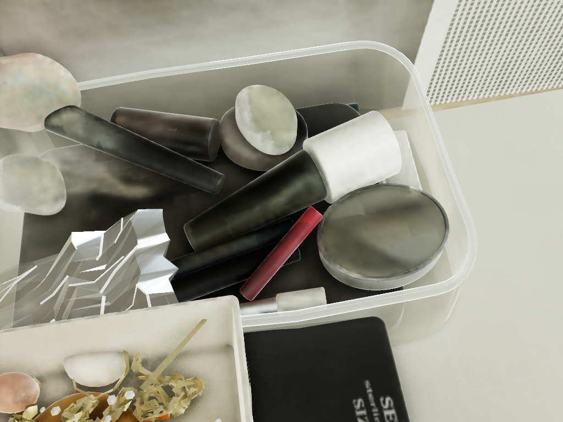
Q1. Looking at this photo, what's the depth of the round compact at (385, 225)?
(1) 6.7 cm
(2) 17.9 cm
(3) 29.3 cm
(4) 11.0 cm
A1. 3

Q2. Depth of the red cosmetic stick at (302, 227) from the viewer?
(1) 28.8 cm
(2) 49.5 cm
A2. 1

Q3. What's the distance from my viewpoint to the tube at (330, 160)?
(1) 4.1 cm
(2) 15.3 cm
(3) 7.9 cm
(4) 29.6 cm
A3. 4

Q4. Quick one: depth of the surface at (227, 275)?
(1) 14.2 cm
(2) 29.2 cm
(3) 60.2 cm
(4) 124.1 cm
A4. 2

Q5. Range to the surface at (177, 177)?
(1) 31.4 cm
(2) 17.3 cm
A5. 1

Q6. What distance separates the surface at (537, 302) from the camera?
(1) 143.6 cm
(2) 30.1 cm
(3) 65.8 cm
(4) 313.5 cm
A6. 2

Q7. Along the viewing direction, how far away is the surface at (261, 233)?
(1) 14.3 cm
(2) 30.3 cm
A7. 2

